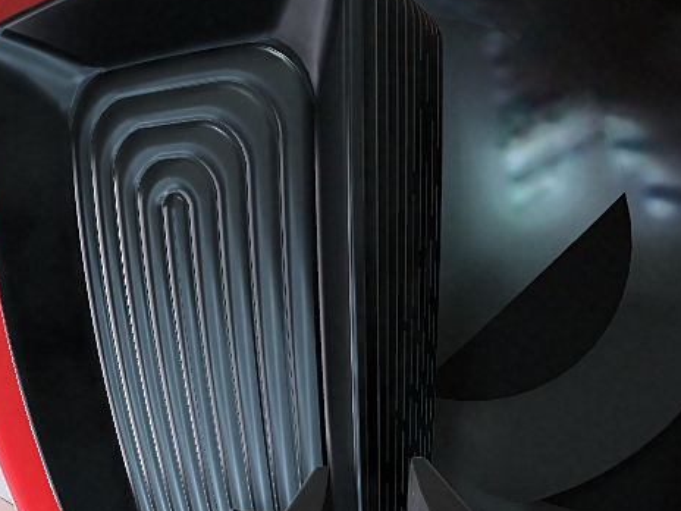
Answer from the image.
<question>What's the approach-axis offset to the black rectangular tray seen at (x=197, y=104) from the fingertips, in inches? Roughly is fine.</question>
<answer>1</answer>
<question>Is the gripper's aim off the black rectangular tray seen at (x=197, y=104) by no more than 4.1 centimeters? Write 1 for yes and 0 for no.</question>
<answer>0</answer>
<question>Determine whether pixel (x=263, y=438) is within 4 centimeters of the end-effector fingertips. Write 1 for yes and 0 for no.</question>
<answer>1</answer>
